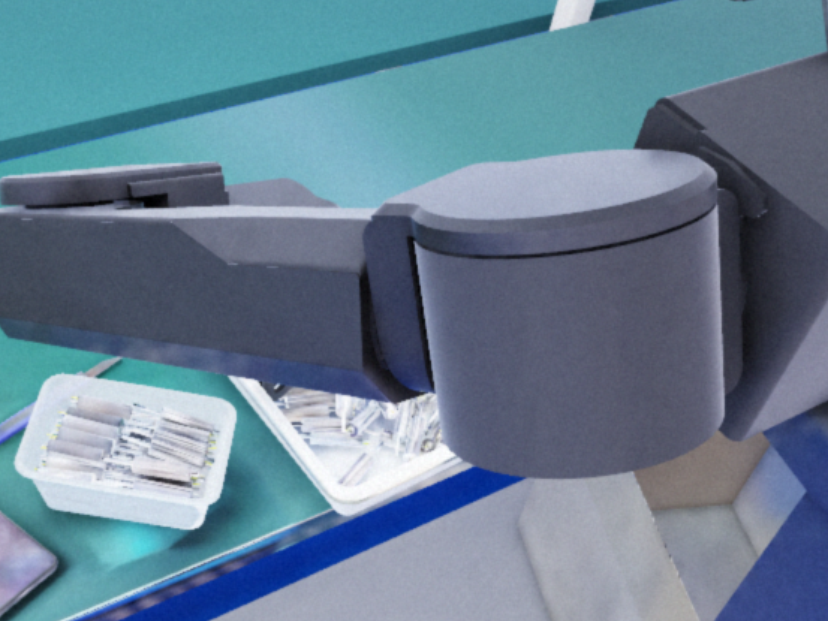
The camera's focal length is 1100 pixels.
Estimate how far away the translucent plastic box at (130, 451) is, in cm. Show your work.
Real span ≈ 17.8 cm
Edges: (24, 435), (225, 467)
Apparent span = √((225 - 24)² + (467 - 435)²) = 204 px
Distance = focal length · real span / apparent span = 1100 · 17.8 / 204 = 96.0 cm
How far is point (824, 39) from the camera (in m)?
1.748
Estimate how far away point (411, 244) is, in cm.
45.7
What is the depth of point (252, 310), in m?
0.531
